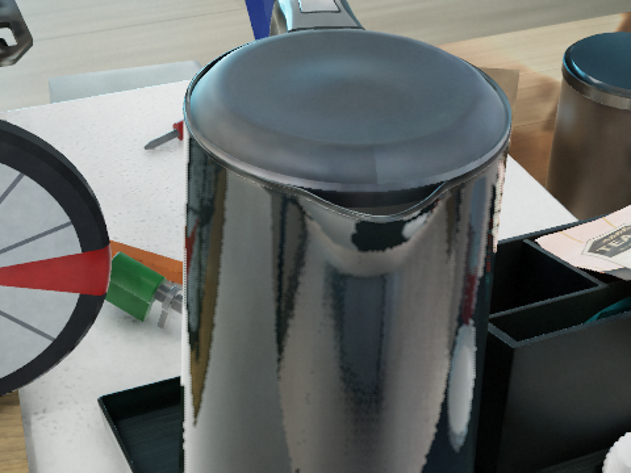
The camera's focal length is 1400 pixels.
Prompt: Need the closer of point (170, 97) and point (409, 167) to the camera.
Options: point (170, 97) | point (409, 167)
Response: point (409, 167)

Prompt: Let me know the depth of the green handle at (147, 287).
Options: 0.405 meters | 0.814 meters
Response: 0.814 meters

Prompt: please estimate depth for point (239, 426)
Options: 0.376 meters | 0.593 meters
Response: 0.593 meters

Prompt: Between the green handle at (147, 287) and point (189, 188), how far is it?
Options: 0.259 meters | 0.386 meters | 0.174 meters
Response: 0.259 meters

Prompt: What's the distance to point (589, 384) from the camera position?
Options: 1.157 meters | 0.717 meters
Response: 0.717 meters

